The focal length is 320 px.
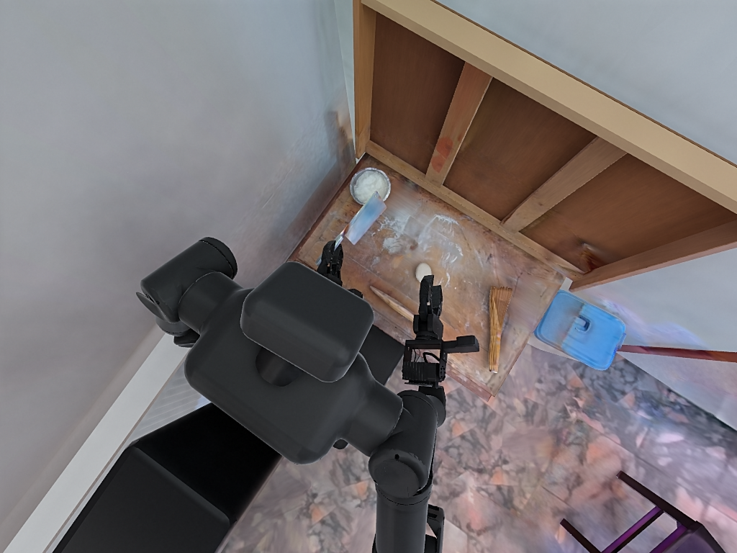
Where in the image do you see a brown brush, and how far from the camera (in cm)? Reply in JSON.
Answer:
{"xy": [501, 305], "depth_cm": 109.8}

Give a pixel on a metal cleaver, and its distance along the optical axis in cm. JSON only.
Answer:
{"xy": [356, 228], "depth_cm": 104.9}

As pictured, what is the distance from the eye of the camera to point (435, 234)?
1.194 metres

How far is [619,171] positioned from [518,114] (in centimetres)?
25.3

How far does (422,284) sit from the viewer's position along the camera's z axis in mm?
829

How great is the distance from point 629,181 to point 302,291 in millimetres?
769

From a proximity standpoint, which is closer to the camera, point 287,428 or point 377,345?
point 287,428

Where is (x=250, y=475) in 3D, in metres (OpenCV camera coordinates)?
(-0.152, 0.255, 0.405)

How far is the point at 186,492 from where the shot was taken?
33.5 centimetres

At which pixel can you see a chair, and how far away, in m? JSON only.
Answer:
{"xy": [694, 538], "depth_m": 1.181}

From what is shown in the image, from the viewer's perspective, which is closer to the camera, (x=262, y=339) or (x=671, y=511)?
(x=262, y=339)

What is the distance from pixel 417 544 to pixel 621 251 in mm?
894

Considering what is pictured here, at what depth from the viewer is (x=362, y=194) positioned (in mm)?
1188

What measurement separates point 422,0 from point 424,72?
0.156 meters

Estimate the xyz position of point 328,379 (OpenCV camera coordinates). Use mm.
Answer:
(-48, 123, 378)

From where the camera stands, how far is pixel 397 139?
1.058 meters

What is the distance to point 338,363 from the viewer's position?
356mm

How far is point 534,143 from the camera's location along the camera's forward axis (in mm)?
765

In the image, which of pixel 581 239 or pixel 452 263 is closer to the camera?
pixel 581 239

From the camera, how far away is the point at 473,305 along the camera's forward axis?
1.154 meters
